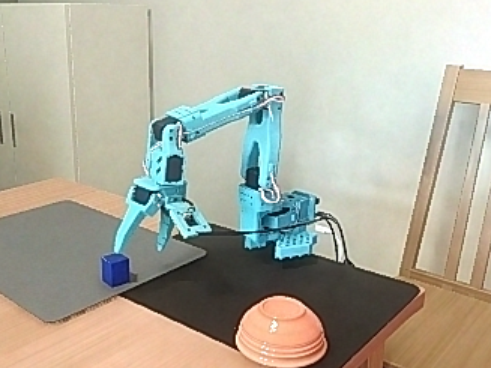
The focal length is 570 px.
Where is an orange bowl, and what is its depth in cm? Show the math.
Pixel: (265, 335)
Opposite edges: (239, 331), (322, 331)
Size in the image = 322 - 239 = 83 px
True size ≈ 9.3 cm
Depth = focal length × true size / size in the image = 570 × 9.3 / 83 = 63.9 cm
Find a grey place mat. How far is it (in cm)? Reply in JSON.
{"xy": [53, 236], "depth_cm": 95.1}
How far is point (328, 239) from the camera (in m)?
1.98
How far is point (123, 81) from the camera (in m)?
2.26
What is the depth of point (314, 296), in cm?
75.8
